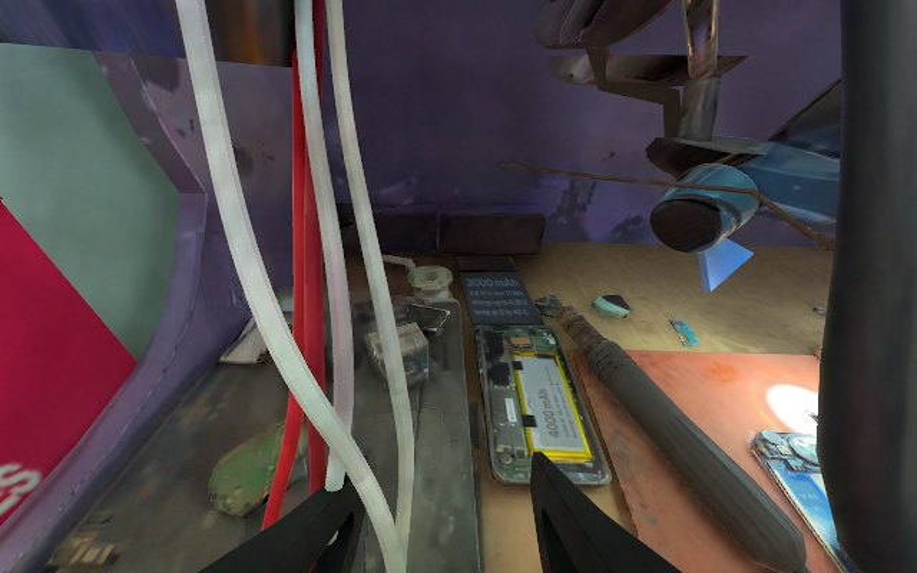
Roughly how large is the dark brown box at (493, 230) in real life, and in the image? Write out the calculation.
Actual size ~ 14.3 cm
Edges: (439, 229), (544, 231)
Size in pixels = sqrt((544 - 439)**2 + (231 - 229)**2) = 105 px
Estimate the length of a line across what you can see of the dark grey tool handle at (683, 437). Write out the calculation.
Actual size ~ 3.0 cm
Edges: (663, 456), (697, 425)
Size in pixels = sqrt((697 - 663)**2 + (456 - 425)**2) = 46 px
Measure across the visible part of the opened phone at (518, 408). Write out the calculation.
Actual size ~ 8.0 cm
Edges: (484, 413), (582, 401)
Size in pixels = sqrt((582 - 484)**2 + (413 - 401)**2) = 99 px
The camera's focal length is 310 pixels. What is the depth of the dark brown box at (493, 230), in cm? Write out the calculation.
Depth = focal length * actual size / size in pixels = 310 * 14.3 / 105 = 42.2 cm
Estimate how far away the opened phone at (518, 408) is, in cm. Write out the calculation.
Depth = focal length * actual size / size in pixels = 310 * 8.0 / 99 = 25.1 cm
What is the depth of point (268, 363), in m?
0.242
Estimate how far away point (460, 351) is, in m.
0.271
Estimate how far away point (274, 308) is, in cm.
5.4
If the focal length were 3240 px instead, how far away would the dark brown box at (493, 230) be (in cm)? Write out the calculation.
Depth = focal length * actual size / size in pixels = 3240 * 14.3 / 105 = 441.3 cm
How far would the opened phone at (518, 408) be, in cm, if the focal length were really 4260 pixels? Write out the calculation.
Depth = focal length * actual size / size in pixels = 4260 * 8.0 / 99 = 344.2 cm
